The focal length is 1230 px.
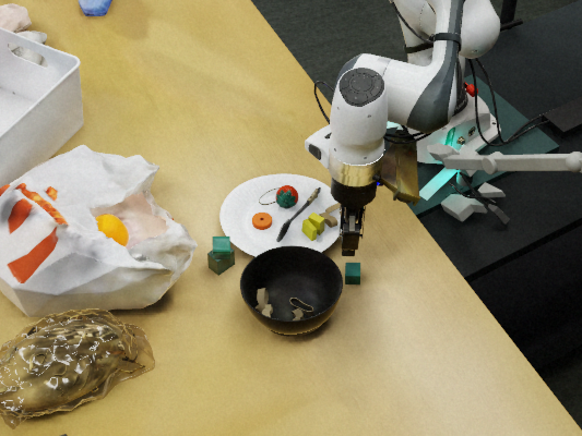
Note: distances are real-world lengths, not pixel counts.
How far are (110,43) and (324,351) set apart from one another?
933 millimetres

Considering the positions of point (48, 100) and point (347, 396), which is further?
point (48, 100)

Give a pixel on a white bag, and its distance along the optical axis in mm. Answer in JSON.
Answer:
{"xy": [25, 232], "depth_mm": 2016}

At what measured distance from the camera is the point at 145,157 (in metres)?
2.350

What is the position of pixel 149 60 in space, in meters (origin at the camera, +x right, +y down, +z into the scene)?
(-0.295, -0.328, 2.560)

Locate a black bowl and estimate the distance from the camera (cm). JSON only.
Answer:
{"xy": [306, 274], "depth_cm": 211.5}

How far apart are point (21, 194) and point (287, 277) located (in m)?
0.475

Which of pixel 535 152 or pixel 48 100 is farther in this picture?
pixel 535 152

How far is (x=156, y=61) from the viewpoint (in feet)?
8.390

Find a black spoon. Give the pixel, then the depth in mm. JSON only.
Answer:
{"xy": [316, 193], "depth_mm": 2247}

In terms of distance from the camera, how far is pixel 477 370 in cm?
199.9

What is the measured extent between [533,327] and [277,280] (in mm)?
1036

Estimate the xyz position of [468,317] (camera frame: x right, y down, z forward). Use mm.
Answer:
(300, 168, 2077)

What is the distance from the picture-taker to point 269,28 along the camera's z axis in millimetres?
2640

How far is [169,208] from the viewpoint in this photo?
2254 millimetres

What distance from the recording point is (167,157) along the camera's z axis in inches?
92.55

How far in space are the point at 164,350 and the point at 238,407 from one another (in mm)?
169

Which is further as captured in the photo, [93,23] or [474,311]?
[93,23]

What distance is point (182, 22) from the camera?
8.706ft

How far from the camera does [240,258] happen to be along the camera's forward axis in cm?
216.7
